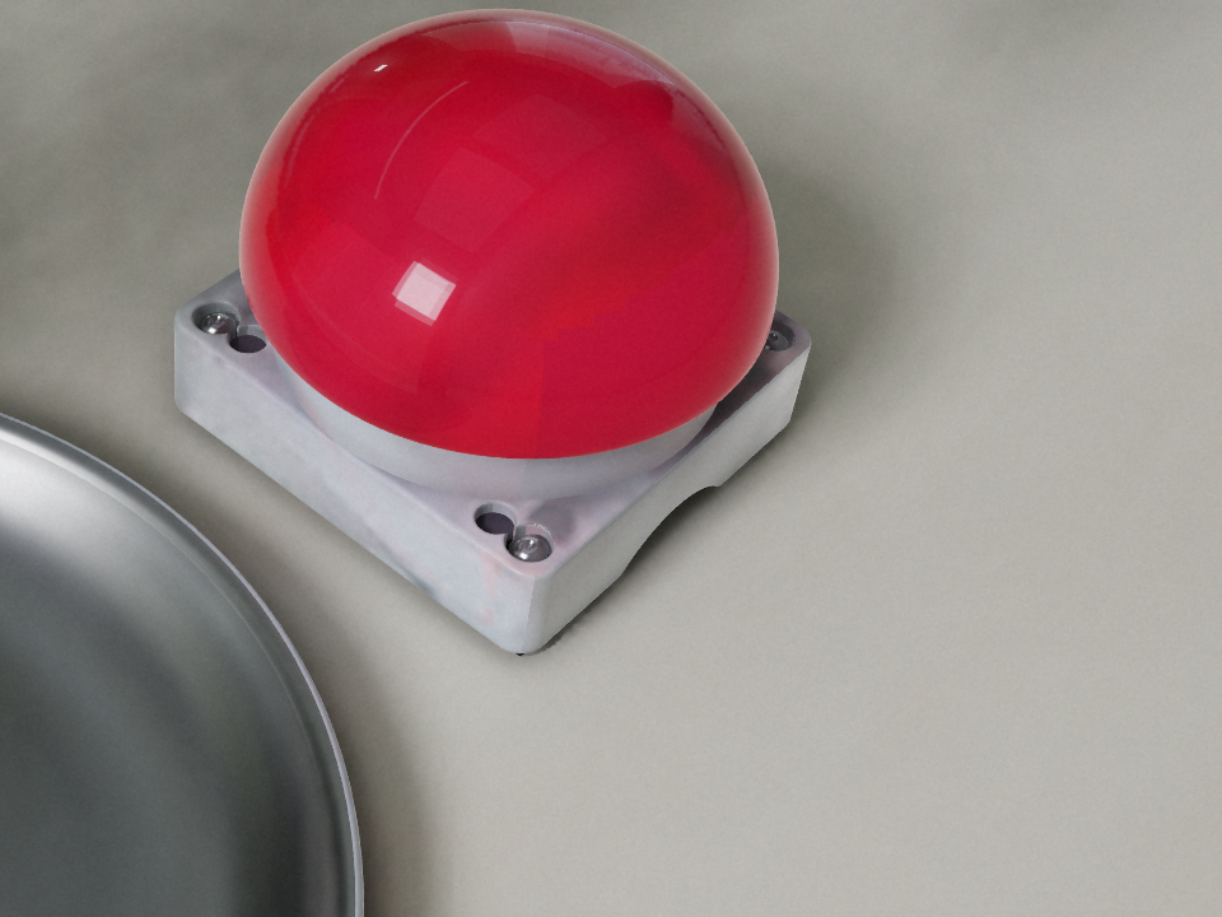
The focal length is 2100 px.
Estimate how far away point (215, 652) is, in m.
0.33
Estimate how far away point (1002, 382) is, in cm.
40.8
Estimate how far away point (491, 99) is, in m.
0.32
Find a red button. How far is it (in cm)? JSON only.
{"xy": [474, 283], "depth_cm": 31.3}
